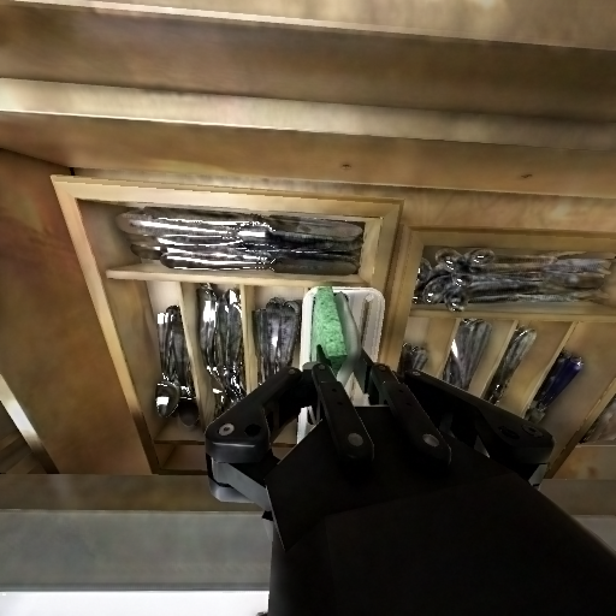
the table knife located at (254,231) camera distance	21 centimeters
nearest to cam (the spoon located at (165,396)|the metal utensil located at (479,289))	The metal utensil
closest between the wooden cutlery tray located at (126,308) and the spot at (588,462)	The wooden cutlery tray located at (126,308)
est. distance the metal utensil located at (479,289) to the wooden cutlery tray located at (126,308)	38 centimeters
distance from camera to the spot at (557,22)	7 centimeters
the spot at (357,102) observed depth	11 centimeters
